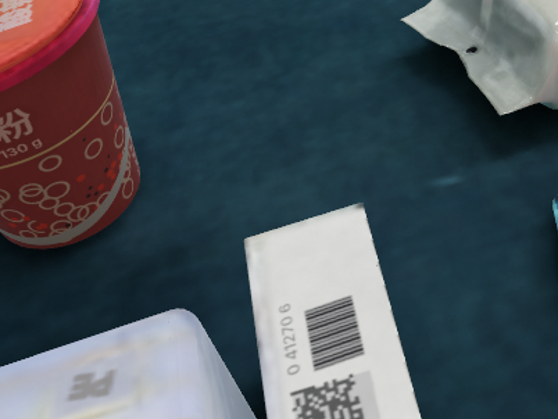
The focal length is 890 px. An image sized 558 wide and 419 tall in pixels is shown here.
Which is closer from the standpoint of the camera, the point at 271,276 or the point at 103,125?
the point at 271,276

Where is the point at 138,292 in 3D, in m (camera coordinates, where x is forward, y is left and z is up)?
(0.444, 0.069, -0.041)

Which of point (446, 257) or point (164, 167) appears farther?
point (164, 167)

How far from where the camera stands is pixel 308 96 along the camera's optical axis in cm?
52.4

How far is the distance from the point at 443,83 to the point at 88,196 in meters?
0.206

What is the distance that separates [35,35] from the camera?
0.400 m

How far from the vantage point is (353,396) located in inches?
11.18

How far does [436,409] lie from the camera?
358 mm

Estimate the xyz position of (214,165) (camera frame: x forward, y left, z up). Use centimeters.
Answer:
(49.9, 3.6, 2.4)

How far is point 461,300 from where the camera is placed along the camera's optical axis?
39.3 centimetres

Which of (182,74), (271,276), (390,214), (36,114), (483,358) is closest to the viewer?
(271,276)

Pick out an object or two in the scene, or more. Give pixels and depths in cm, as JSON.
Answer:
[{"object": "long box", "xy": [332, 319], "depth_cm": 30.8}]

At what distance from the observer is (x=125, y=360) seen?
28.6 centimetres

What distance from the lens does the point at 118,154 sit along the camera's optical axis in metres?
0.467

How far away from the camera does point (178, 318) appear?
29.3 centimetres

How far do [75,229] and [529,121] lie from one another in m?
0.245

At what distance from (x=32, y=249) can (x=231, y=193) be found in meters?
0.110

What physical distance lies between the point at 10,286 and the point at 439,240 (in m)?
0.221
